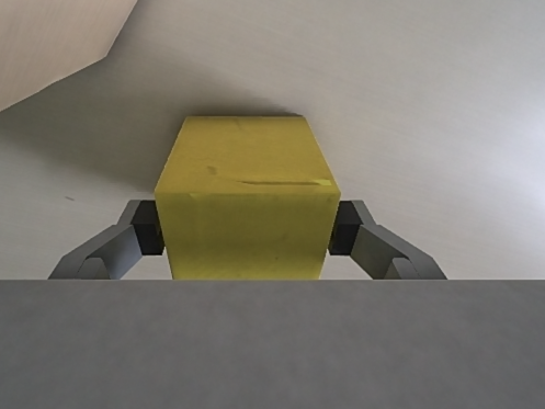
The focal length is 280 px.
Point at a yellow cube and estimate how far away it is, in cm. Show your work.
Position in the image: (213, 195)
Endpoints: (154, 197), (339, 197)
Apparent size = 339 - 154 = 185 px
Real size: about 5.8 cm
Depth = focal length * real size / apparent size = 280 * 5.8 / 185 = 8.8 cm
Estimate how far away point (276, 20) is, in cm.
11.6
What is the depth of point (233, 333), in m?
0.063
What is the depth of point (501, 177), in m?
0.160
